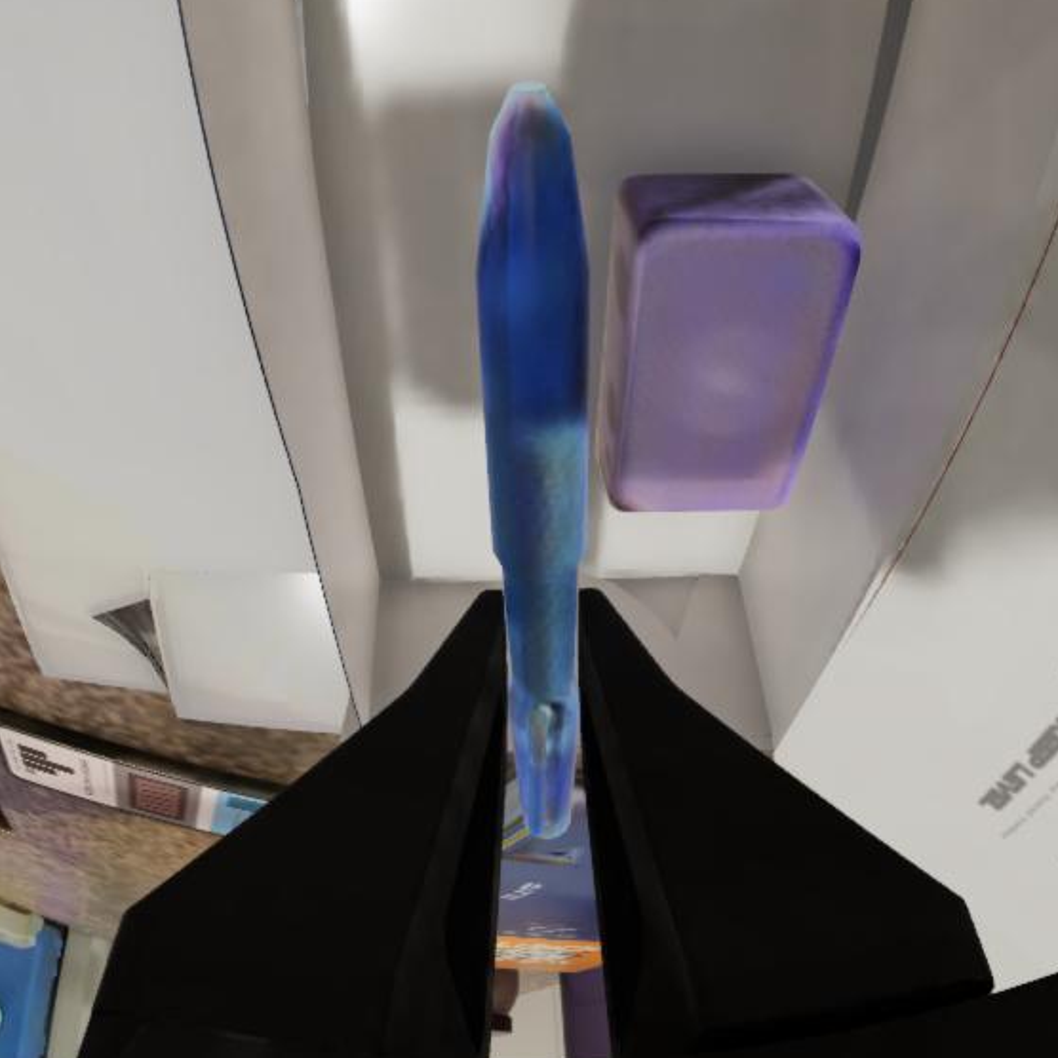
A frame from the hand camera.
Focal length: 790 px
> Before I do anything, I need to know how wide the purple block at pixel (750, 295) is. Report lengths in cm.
My estimate is 4.6 cm.
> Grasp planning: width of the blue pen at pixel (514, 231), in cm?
1.1 cm wide.
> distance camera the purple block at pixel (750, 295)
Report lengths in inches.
Estimated at 5.3 in.
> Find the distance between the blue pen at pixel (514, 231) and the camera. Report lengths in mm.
It's roughly 68 mm from the lens.
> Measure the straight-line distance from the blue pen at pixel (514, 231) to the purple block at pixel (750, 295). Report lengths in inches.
Roughly 3.0 in in a straight line.
